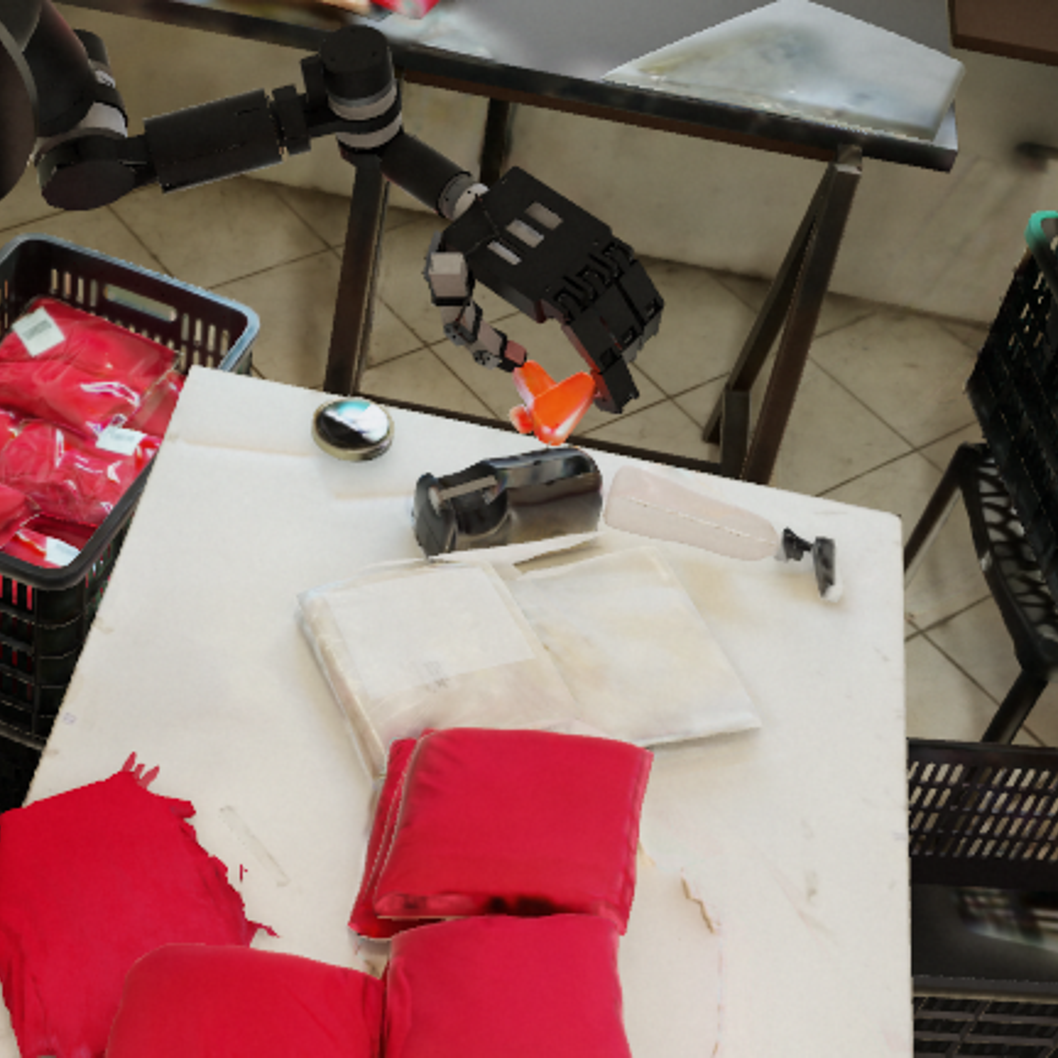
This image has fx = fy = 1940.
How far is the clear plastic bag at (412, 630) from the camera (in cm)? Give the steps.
Real span ≈ 15.5 cm
Edge pixels: (348, 647), (504, 607)
Apparent span = sqrt((504 - 348)^2 + (647 - 607)^2) = 161 px
Depth = focal length * real span / apparent span = 1940 * 15.5 / 161 = 186.8 cm
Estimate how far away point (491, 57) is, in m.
2.69
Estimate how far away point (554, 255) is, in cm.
183.0
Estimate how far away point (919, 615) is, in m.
3.12
